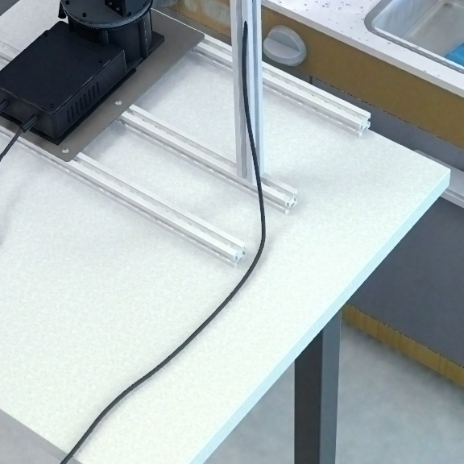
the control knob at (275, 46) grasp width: 0.05 meters
